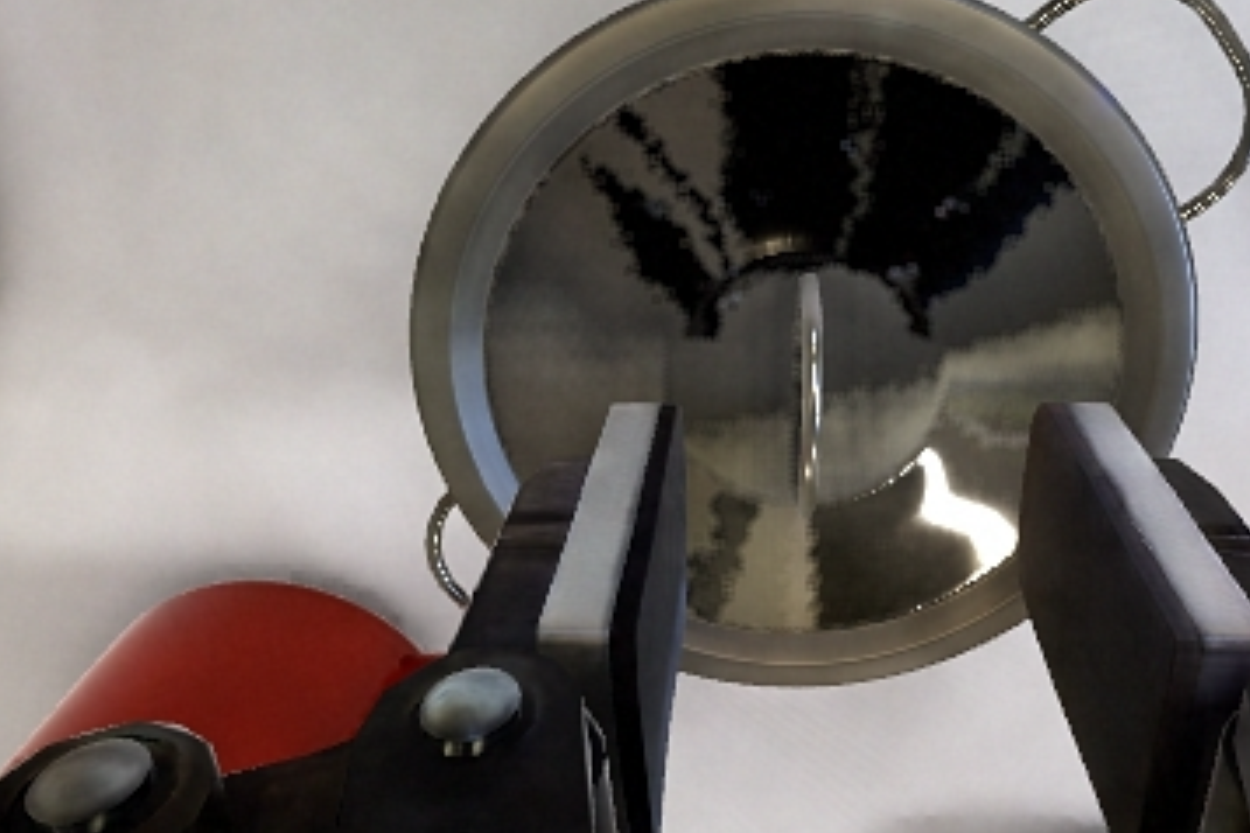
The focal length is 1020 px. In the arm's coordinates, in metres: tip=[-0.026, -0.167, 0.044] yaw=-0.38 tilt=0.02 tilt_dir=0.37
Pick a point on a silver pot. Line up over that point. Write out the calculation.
Silver pot: pixel (1248, 75)
Spot straight below the gripper: (831, 363)
Error right in the picture ≈ 0.050 m
Error up in the picture ≈ 0.034 m
Picture right, in the arm's axes = (cos(yaw), sin(yaw)) = (cos(-0.38), sin(-0.38)) = (0.929, -0.371)
Picture up, in the arm's axes = (-sin(yaw), cos(yaw)) = (0.371, 0.929)
Move = error right × picture right + error up × picture up = 0.050 × (0.929, -0.371) + 0.034 × (0.371, 0.929) = (0.059, 0.013) m
Target = tip + move = (-0.026, -0.167) + (0.059, 0.013) = (0.033, -0.154) m
Length of the move = √(0.059² + 0.013²) = 0.060 m
Lined up to begin with (within 0.02 m)? 0.060 ≥ 0.02, so no
